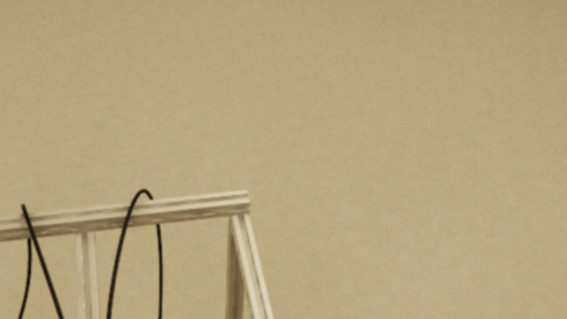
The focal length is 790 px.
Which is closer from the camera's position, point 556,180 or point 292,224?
point 292,224

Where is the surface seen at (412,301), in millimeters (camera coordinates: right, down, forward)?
(278, 305, 1689)

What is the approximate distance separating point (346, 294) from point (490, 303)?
31.6cm

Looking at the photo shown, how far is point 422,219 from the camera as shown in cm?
185.8

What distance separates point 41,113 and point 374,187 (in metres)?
0.862

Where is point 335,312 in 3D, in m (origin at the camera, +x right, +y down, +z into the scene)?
(0.110, 0.323, 1.654)

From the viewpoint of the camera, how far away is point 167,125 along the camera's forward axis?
79.70 inches

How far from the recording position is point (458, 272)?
1.753 metres

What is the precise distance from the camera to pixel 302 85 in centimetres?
217.8

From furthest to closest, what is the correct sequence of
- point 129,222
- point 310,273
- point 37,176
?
point 37,176, point 310,273, point 129,222

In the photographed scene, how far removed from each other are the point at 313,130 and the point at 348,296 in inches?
20.65

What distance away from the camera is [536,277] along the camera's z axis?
1.759 metres

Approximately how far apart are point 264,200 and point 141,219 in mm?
1008

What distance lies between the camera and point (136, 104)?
2.072 meters

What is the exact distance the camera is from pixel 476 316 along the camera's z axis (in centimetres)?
167.3

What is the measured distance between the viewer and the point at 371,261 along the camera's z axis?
5.771ft

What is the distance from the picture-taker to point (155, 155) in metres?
1.946

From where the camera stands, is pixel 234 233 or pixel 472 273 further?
pixel 472 273

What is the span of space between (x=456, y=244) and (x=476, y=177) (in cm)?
23.9

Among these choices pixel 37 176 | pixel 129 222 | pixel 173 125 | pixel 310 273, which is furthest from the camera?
pixel 173 125

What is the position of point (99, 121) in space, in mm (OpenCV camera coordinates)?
(-467, -97, 2018)

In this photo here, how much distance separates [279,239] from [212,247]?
0.151m

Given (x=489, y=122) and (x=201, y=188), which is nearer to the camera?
(x=201, y=188)
